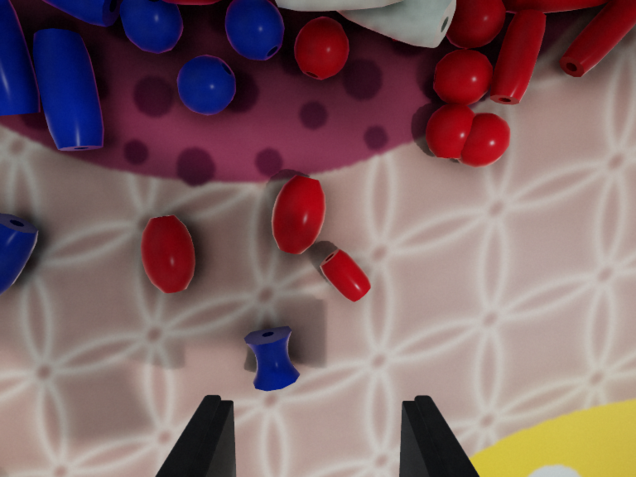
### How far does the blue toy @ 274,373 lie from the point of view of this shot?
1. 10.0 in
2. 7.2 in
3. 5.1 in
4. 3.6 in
3

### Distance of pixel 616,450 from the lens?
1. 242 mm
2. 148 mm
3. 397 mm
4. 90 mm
2

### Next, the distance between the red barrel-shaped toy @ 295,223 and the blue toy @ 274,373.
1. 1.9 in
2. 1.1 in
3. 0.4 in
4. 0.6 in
1

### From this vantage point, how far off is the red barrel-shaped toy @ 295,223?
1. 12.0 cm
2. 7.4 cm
1

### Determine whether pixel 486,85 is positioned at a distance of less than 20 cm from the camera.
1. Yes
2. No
1

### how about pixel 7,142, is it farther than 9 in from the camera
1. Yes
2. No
2

